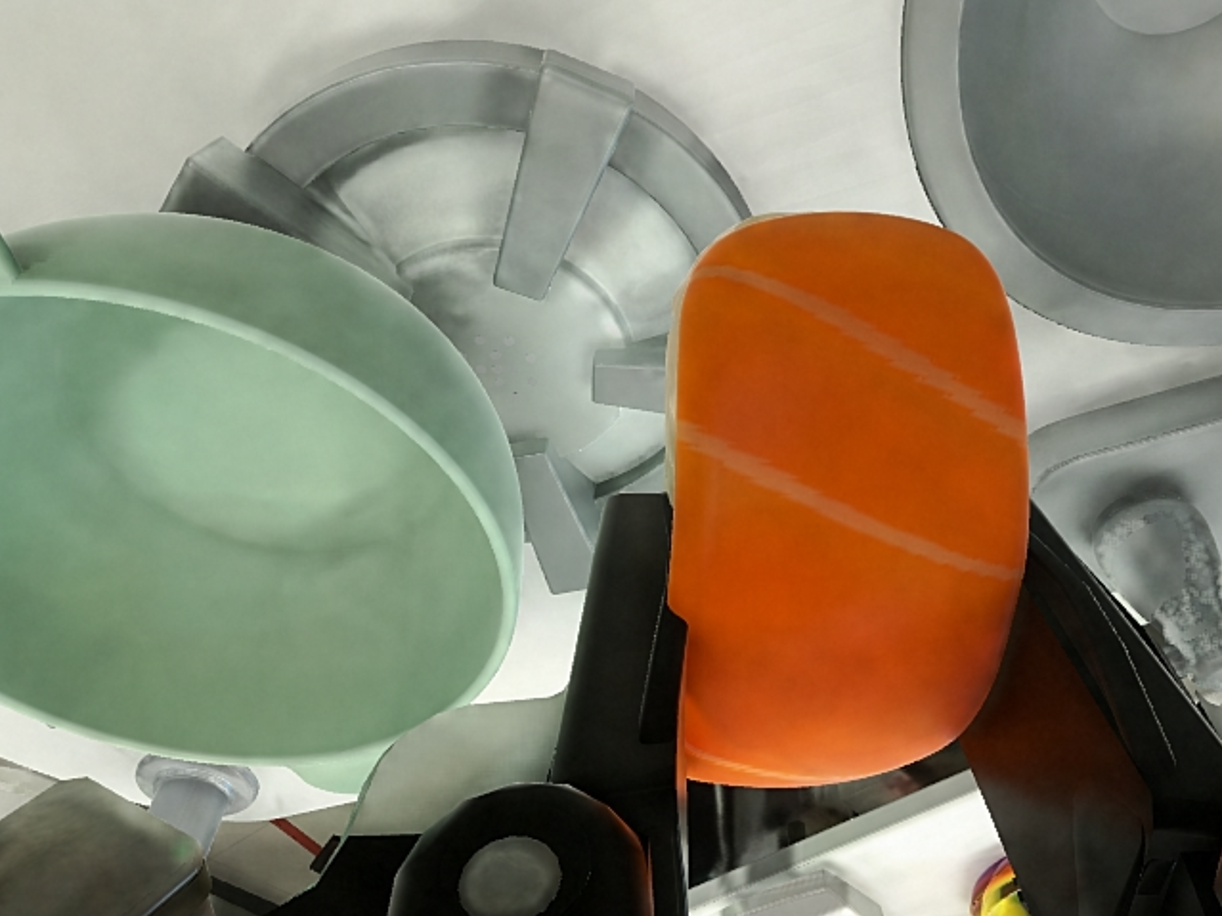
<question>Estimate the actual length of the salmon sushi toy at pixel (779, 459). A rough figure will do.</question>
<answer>5 cm</answer>
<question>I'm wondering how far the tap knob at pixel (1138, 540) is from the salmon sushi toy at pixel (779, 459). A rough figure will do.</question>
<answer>20 cm</answer>
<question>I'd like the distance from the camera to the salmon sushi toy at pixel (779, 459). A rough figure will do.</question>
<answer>6 cm</answer>
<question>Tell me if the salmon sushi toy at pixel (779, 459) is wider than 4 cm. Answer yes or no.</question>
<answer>No</answer>
